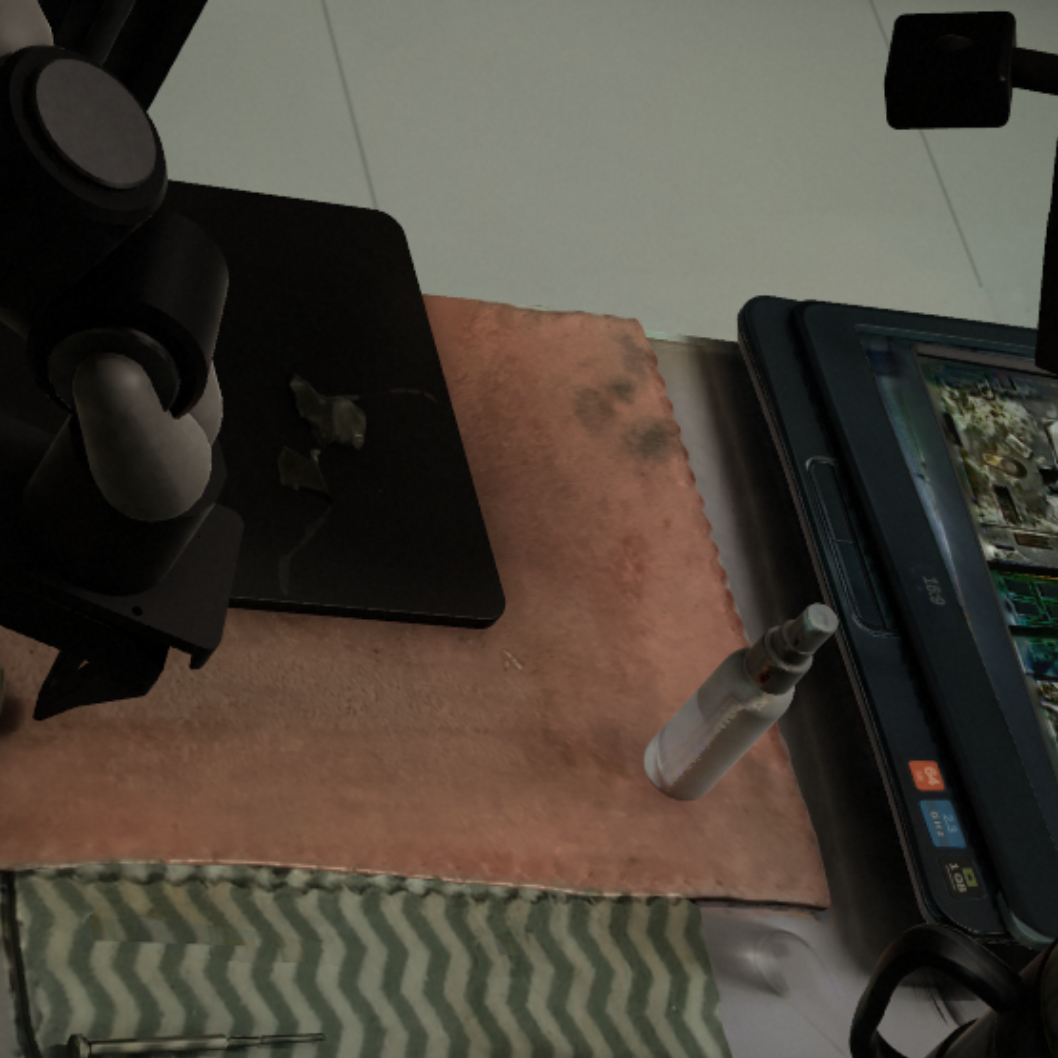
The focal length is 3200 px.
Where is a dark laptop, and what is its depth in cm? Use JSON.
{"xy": [1018, 879], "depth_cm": 126.4}
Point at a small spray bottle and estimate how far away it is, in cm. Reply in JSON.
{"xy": [717, 721], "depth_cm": 123.7}
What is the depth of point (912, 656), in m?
1.327
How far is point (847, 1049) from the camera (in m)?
1.246
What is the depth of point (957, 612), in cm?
135.1
